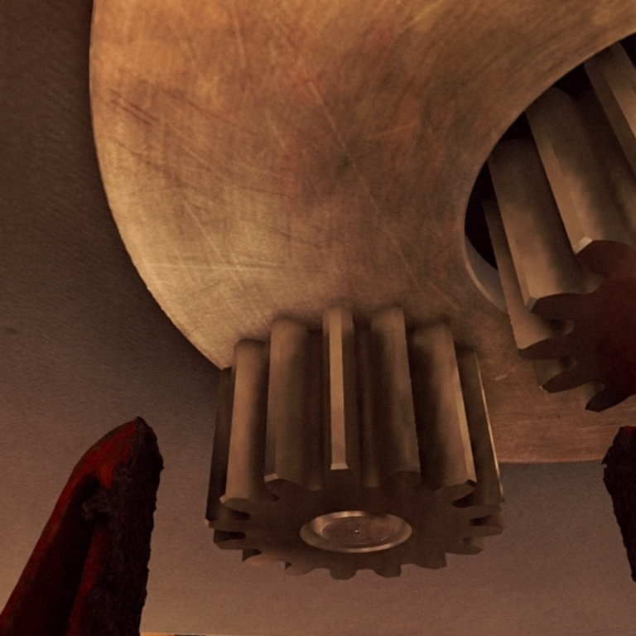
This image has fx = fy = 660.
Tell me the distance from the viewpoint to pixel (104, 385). 124 mm
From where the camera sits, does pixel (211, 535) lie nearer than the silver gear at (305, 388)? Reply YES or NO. NO
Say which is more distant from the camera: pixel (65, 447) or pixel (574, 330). pixel (65, 447)
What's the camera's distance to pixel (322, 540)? 99 mm
